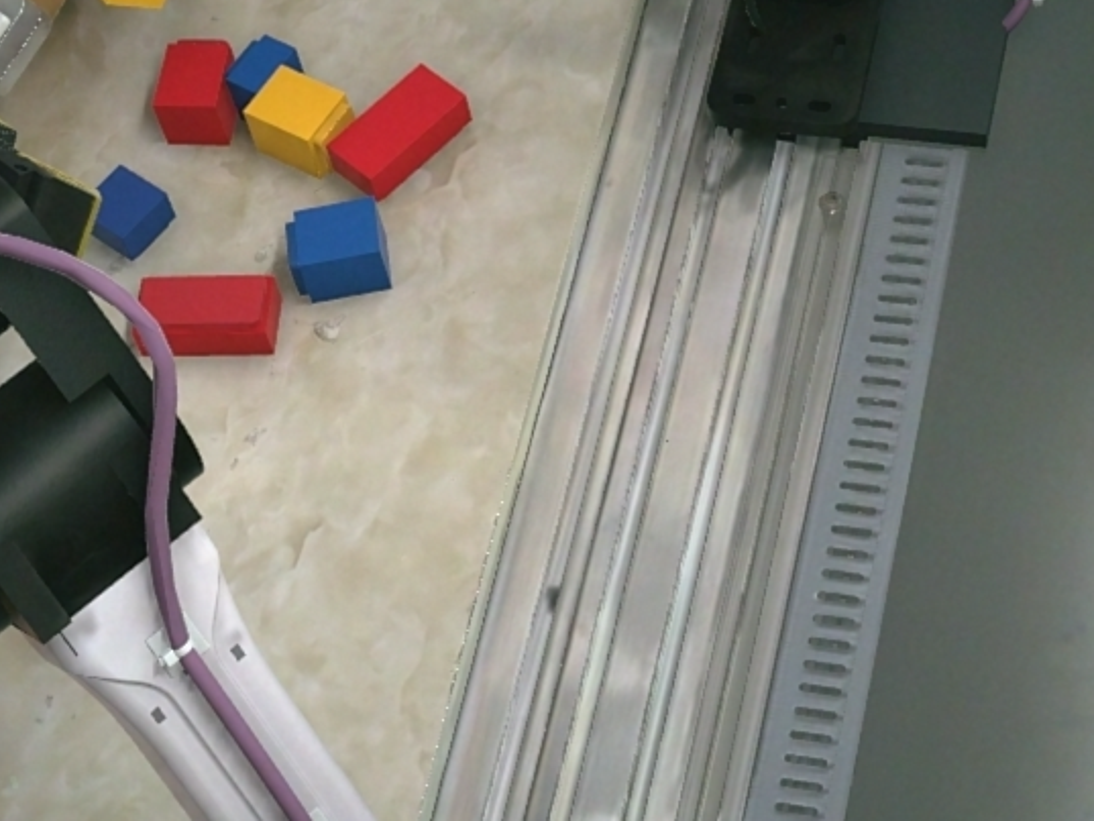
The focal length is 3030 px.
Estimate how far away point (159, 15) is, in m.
1.528
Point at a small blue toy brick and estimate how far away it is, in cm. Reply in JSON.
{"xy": [125, 221], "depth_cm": 142.9}
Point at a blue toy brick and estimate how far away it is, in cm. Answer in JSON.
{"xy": [322, 257], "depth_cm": 138.8}
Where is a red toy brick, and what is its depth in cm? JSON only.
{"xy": [412, 123], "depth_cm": 143.1}
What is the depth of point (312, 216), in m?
1.402
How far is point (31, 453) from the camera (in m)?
0.948
